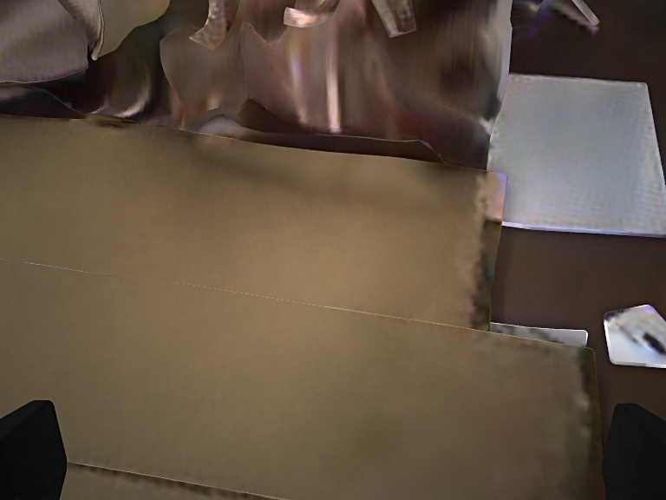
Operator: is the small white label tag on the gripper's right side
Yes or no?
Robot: yes
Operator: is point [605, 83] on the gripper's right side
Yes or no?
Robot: yes
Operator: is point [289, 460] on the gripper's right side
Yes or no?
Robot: no
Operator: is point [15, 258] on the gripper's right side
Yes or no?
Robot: no
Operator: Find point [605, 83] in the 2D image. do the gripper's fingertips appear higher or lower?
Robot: lower
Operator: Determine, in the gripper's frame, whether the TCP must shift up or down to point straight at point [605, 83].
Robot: down
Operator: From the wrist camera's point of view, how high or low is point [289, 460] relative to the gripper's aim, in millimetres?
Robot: down by 146 millimetres
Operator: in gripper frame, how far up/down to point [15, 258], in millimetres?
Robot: down by 107 millimetres
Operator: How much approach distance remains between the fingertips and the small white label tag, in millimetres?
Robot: roughly 203 millimetres
